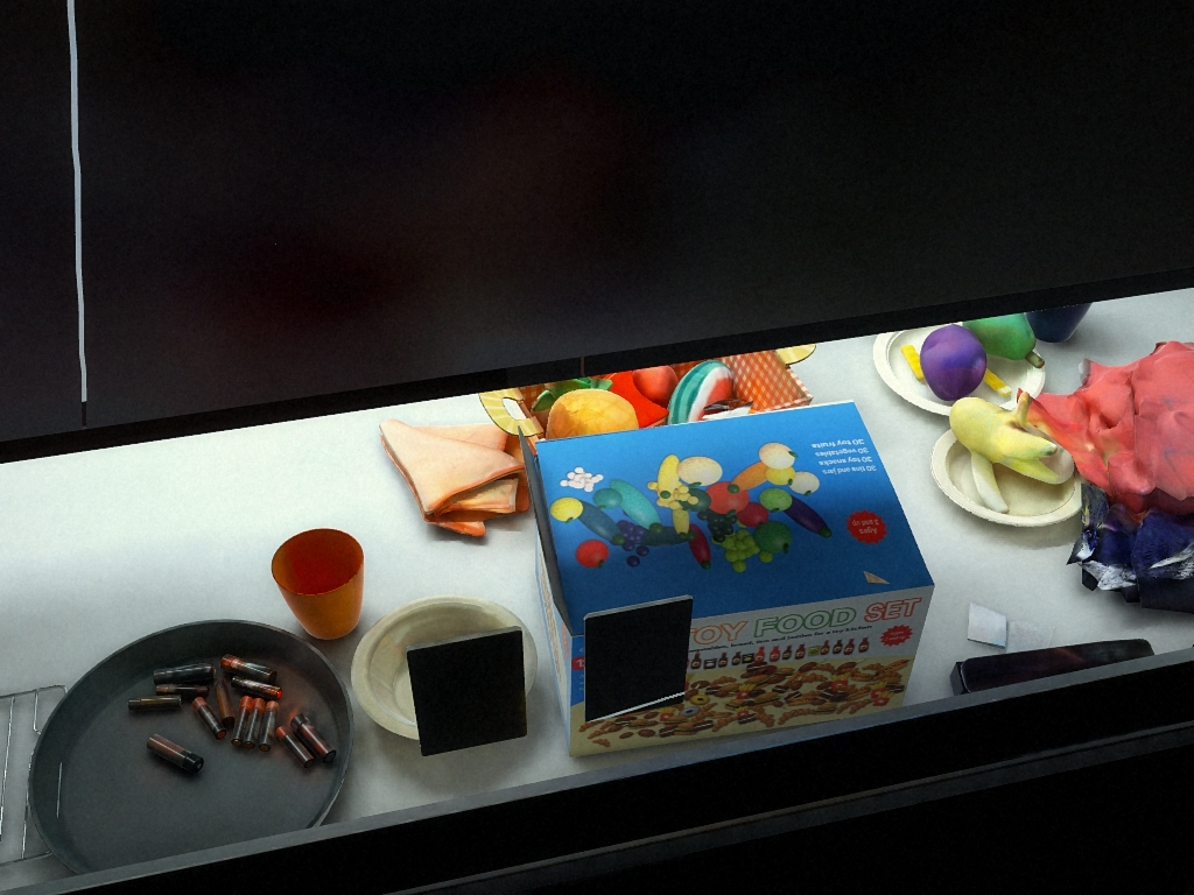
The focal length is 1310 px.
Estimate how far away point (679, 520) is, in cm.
102.7
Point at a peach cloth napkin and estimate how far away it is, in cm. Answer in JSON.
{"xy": [490, 479], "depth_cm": 126.2}
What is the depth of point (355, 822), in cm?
92.7
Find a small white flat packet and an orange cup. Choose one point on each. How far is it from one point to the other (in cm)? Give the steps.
Small white flat packet: pixel (978, 625), depth ≈ 117.4 cm
Orange cup: pixel (325, 565), depth ≈ 117.4 cm
Offset in the image plane ≈ 58.9 cm
Depth offset = 117.4 − 117.4 = 0.0 cm
Distance = √(offset in the image plane² + depth offset²) = √(58.9² + 0.0²) = 58.9 cm
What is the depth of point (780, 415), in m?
1.112
